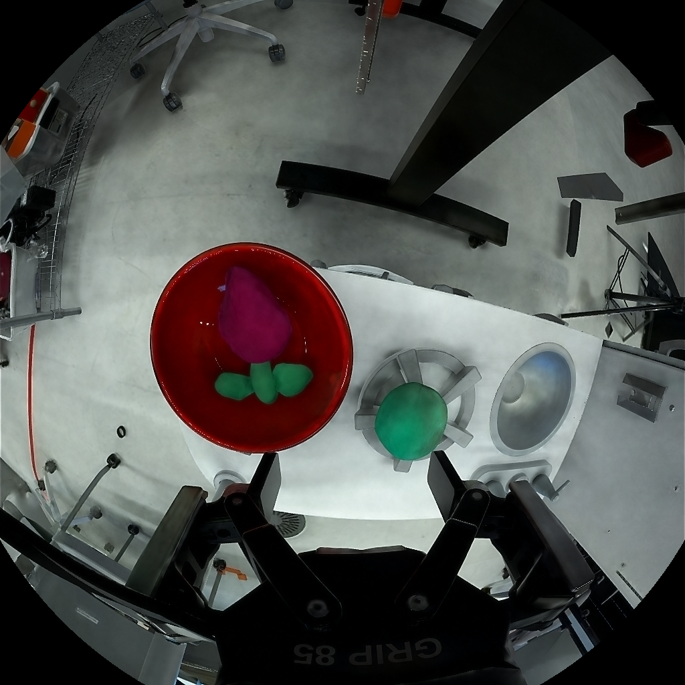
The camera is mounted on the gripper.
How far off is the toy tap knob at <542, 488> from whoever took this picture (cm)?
Somewhere near 27.9 centimeters.
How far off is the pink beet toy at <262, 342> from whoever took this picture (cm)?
Somewhere near 19.0 centimeters.
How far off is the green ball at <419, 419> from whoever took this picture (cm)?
Somewhere near 19.6 centimeters.
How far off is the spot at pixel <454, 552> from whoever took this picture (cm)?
Somewhere near 6.1 centimeters.
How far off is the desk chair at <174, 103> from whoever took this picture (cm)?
Somewhere near 50.0 centimeters.
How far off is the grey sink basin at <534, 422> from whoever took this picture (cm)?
Somewhere near 33.6 centimeters.
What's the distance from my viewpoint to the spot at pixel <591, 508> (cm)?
I'd say 22.9 centimeters.
